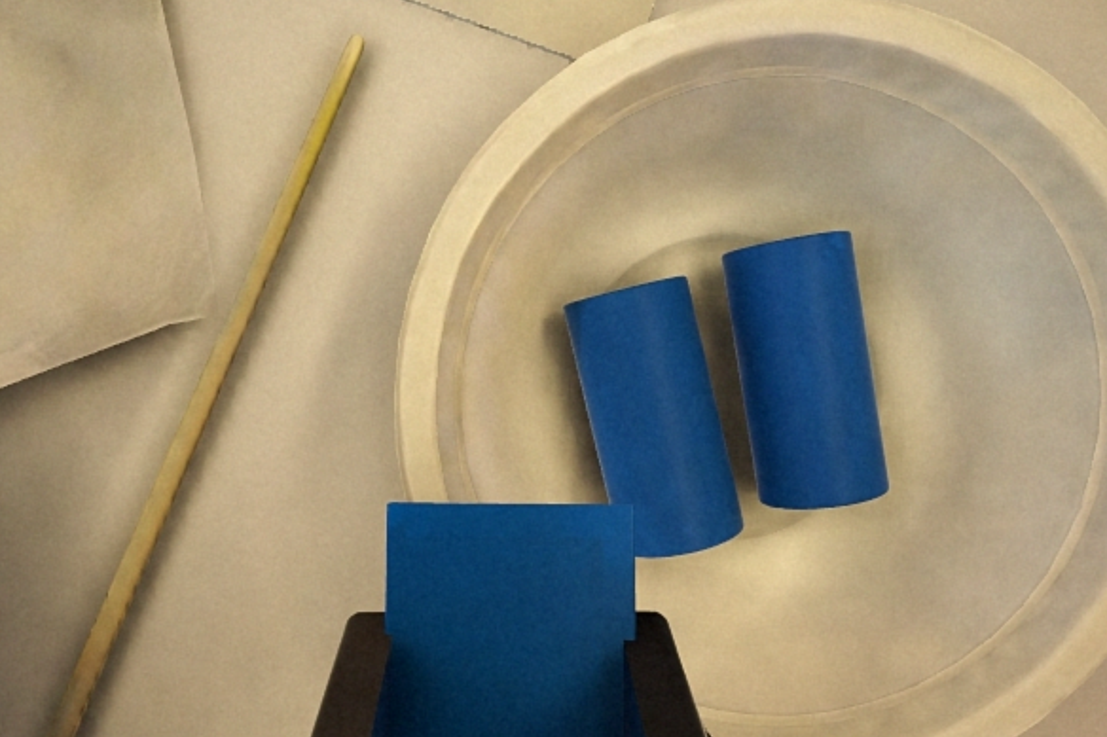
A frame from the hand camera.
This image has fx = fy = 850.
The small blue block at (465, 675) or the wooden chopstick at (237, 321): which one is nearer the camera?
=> small blue block
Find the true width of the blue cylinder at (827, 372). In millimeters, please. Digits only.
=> 28
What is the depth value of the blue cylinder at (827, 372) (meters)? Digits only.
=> 0.186
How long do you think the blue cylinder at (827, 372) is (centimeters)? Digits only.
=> 6.0
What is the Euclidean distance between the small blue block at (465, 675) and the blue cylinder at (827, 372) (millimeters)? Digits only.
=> 121
